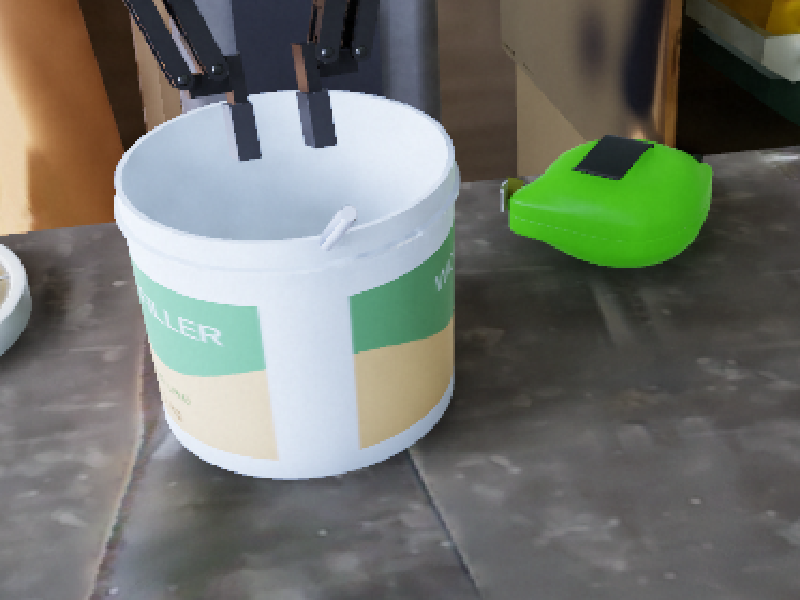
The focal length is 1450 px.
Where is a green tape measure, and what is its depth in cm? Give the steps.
Position in the image: (616, 215)
Opposite edges: (503, 184), (707, 215)
Apparent size = sqrt((707 - 503)^2 + (215 - 184)^2) = 206 px
Actual size ≈ 8.2 cm
Distance = focal length * actual size / apparent size = 1450 * 8.2 / 206 = 57.7 cm
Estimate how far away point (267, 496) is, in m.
0.459
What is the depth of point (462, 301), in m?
0.553
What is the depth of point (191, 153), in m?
0.503
